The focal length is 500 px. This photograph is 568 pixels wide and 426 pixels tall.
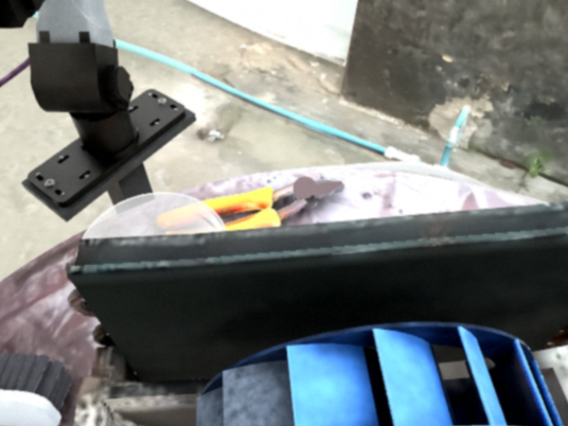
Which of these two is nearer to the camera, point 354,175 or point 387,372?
point 387,372

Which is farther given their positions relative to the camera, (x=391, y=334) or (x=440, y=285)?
(x=440, y=285)

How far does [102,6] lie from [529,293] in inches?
18.09

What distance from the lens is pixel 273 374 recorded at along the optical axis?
220mm

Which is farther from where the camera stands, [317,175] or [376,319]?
[317,175]

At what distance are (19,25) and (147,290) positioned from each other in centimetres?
21.2

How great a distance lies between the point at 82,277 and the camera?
227 millimetres

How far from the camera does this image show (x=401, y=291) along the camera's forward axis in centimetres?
27.0

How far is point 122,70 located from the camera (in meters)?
0.504

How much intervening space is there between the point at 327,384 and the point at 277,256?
0.061 meters

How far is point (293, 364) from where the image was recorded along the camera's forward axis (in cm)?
20.6

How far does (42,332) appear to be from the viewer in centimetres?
46.8

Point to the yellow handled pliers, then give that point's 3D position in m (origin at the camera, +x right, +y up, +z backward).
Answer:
(265, 198), at (-0.021, 0.016, -0.545)

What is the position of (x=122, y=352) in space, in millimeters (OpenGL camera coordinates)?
(-97, -83, -297)

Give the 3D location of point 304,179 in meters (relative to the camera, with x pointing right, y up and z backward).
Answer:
(0.022, 0.037, -0.550)

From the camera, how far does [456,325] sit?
211mm

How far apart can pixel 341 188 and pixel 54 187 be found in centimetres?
32.3

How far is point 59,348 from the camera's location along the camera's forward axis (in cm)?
45.9
